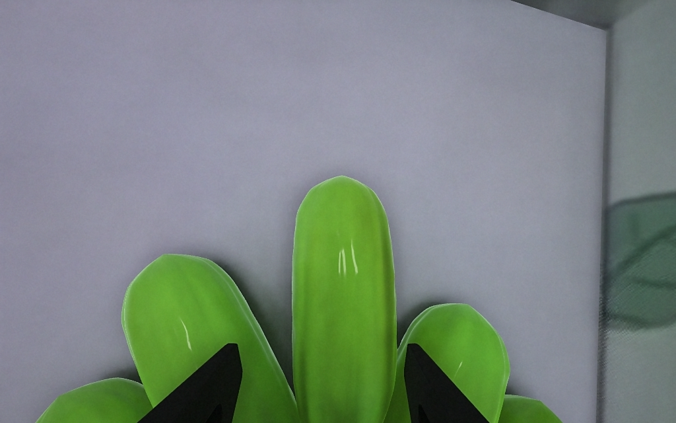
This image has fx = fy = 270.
How far must I push the gripper forward so the fingertips line up with the green elongated vegetable @ (352, 223)?
a. 0.086 metres
b. 0.058 metres
c. 0.039 metres
d. 0.026 metres
c. 0.039 metres
what in-plane offset gets the end effector aligned with the green elongated vegetable @ (352, 223) in the wrist cam view
a. 0.011 metres right and 0.029 metres down
b. 0.011 metres right and 0.029 metres up
b. 0.011 metres right and 0.029 metres up
Would the tool's pointing direction hit within 0.017 metres of the surface at (372, 196)?
a. No
b. Yes
a. No
The surface at (659, 95) or the surface at (644, 218): which one is nearer the fingertips?
a. the surface at (659, 95)
b. the surface at (644, 218)
b. the surface at (644, 218)
Still short of the surface at (372, 196) after the jaws advance 0.071 metres straight ahead?
a. Yes
b. No
b. No
